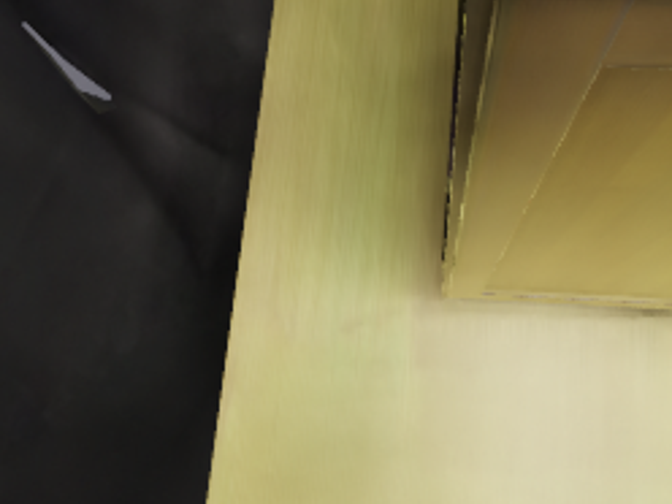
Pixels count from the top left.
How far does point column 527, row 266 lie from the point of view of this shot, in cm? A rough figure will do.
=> Around 45 cm.
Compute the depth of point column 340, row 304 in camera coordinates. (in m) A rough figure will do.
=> The depth is 0.70 m.
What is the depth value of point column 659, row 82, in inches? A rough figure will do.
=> I'd estimate 7 in.
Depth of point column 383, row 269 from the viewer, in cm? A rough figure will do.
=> It's about 70 cm away.
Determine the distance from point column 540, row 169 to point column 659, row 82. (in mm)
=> Estimated: 68 mm.
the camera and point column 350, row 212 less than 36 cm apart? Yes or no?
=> No
